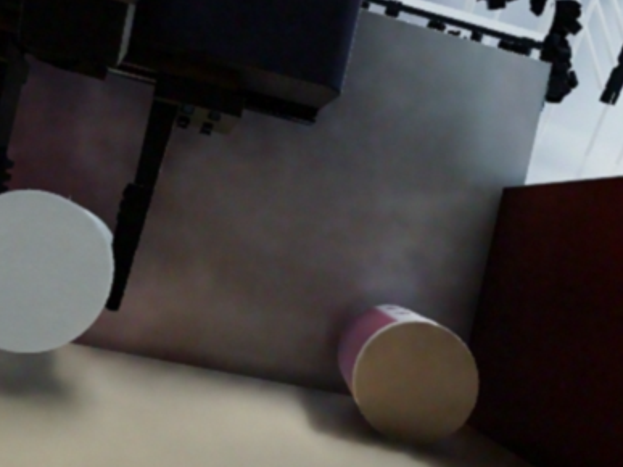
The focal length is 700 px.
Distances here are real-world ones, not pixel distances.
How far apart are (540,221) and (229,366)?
13.3 cm

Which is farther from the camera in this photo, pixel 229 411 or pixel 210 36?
pixel 229 411

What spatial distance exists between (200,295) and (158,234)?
0.096 feet

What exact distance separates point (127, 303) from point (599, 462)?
17.2cm

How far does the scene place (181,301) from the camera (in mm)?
275

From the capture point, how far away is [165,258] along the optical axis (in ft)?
0.896

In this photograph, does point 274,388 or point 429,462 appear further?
point 274,388

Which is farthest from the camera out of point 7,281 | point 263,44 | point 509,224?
point 509,224

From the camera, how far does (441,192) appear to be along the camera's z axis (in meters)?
0.300

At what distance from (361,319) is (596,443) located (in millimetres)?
92

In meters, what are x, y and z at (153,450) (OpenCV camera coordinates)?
(-0.037, 0.051, 0.162)

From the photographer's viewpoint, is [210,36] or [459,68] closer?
[210,36]

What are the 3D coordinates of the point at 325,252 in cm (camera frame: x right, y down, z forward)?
(0.6, 0.8, 28.9)

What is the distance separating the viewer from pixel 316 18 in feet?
0.667

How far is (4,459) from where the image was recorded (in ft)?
0.438

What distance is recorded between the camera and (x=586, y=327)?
23.3 cm

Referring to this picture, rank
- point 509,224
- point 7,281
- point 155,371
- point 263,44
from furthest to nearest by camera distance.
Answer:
point 509,224, point 155,371, point 263,44, point 7,281

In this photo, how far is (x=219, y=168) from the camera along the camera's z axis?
27.8 cm

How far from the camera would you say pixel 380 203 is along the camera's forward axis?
294 mm

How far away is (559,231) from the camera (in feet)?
0.852

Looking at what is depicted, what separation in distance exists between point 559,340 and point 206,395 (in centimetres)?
12.1

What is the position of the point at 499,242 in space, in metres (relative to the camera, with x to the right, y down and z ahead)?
(0.078, 0.004, 0.299)

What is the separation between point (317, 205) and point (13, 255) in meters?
0.136
